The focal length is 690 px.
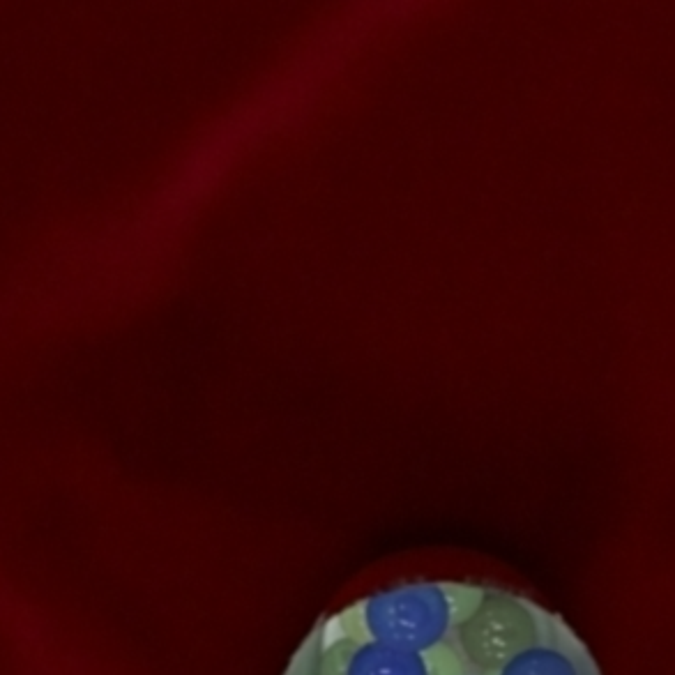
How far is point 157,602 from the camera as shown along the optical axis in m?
0.13

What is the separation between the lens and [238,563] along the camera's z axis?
132 mm

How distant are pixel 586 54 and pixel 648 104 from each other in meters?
0.02

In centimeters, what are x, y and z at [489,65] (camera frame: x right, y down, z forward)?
(2.8, -5.2, 12.3)

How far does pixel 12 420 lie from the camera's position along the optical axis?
136 mm

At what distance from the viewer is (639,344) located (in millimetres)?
120

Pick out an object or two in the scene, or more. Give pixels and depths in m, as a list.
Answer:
- green marble (510, 630): 0.111 m

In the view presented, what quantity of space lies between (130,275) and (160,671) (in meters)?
0.08

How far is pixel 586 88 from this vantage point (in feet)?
0.40

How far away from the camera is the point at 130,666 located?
0.447 ft

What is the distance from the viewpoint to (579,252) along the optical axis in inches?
4.79

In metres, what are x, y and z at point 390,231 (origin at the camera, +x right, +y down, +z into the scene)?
(0.010, -0.020, 0.126)

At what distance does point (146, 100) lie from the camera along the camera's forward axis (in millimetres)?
132

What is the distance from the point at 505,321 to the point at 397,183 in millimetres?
33
